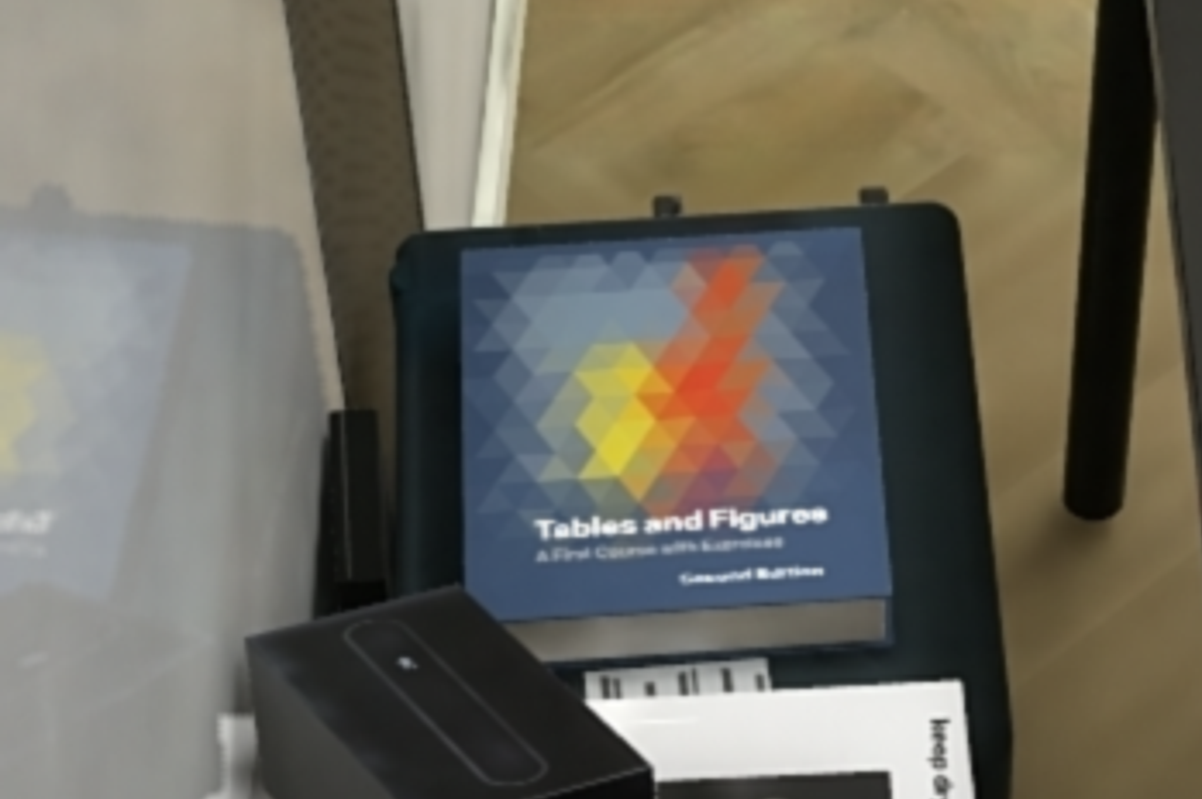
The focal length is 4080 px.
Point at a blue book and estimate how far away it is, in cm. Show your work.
Position in the image: (666, 521)
Endpoints: (461, 463), (877, 437)
Size in pixels = √((877 − 461)² + (463 − 437)²) = 417 px
Real size ≈ 20.2 cm
Depth = focal length × real size / size in pixels = 4080 × 20.2 / 417 = 197.6 cm
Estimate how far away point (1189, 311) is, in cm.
174.6
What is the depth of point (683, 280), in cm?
205.1
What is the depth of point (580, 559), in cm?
195.0
